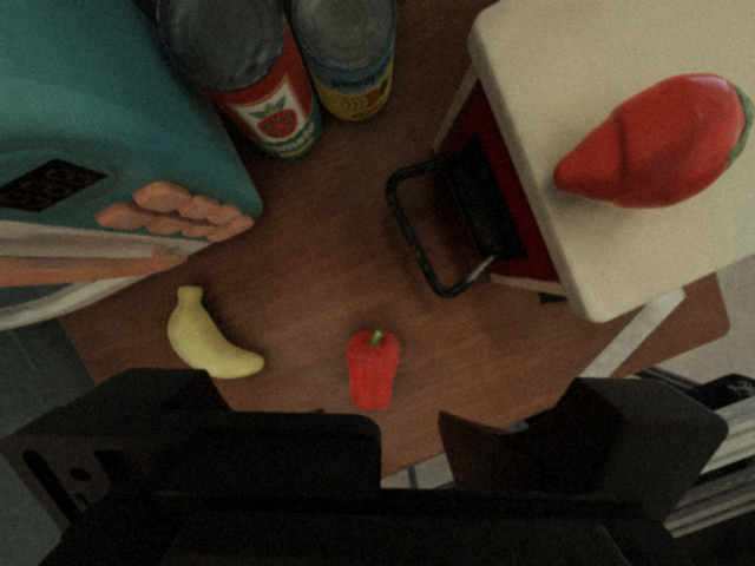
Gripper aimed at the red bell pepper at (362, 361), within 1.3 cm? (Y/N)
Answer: N
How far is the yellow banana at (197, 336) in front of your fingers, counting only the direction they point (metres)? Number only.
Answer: 0.047
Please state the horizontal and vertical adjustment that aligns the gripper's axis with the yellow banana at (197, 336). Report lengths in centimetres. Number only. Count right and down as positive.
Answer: -15.2, -2.8
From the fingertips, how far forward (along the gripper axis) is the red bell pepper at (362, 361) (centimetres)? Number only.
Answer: 3.1
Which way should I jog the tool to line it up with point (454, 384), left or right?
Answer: right
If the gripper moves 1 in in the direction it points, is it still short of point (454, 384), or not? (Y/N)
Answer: Y
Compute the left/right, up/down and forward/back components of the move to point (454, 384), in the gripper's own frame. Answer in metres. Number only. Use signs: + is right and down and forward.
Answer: 0.072, 0.036, 0.066
